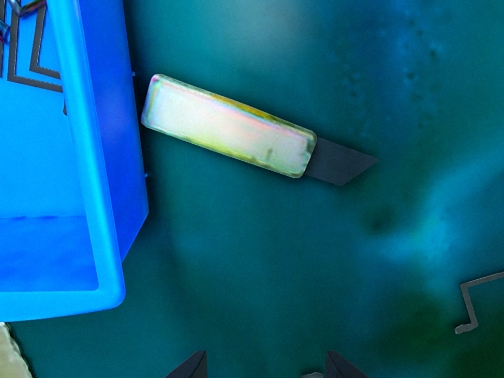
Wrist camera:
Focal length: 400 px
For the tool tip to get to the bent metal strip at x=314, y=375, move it 0.028 metres to the right, 0.076 metres down and 0.095 metres forward.
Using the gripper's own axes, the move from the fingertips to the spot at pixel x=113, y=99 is 0.058 metres to the left, 0.078 metres up and 0.048 metres forward.
